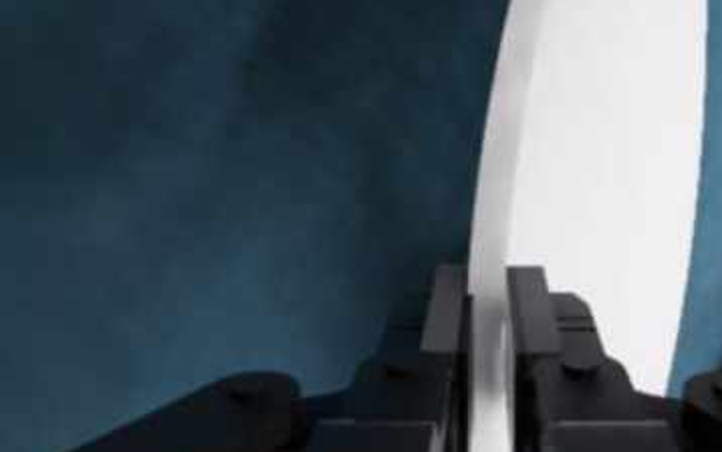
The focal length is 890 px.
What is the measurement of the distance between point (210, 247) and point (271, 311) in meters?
0.024

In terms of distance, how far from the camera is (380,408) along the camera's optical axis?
4.20 inches

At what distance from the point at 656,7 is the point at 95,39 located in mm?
176

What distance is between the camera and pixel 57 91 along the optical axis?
167mm

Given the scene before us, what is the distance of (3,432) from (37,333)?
0.019 metres

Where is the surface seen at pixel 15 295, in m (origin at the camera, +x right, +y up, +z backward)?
(-0.061, -0.012, -0.172)

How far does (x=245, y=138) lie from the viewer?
194mm

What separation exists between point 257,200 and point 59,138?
0.045 metres

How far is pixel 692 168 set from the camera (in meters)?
0.308

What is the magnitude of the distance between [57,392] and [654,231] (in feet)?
0.654

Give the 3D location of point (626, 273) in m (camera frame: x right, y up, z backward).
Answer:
(0.089, -0.016, -0.291)

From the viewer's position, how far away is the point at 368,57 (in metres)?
0.210

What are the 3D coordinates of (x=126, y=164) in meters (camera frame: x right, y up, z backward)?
(-0.044, 0.012, -0.179)

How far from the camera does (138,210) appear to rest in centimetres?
18.3

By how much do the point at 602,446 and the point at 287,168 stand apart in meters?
0.127

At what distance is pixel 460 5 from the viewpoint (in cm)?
22.5

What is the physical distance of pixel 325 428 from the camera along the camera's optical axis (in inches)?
3.69

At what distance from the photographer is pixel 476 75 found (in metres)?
0.235
